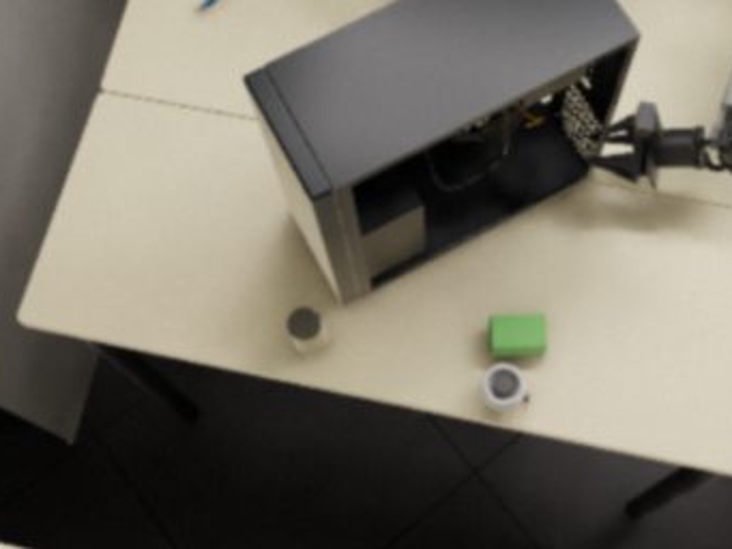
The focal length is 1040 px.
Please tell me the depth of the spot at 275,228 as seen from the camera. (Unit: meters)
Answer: 1.63
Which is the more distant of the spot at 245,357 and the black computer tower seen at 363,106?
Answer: spot at 245,357
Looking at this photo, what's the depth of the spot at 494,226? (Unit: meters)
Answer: 1.59
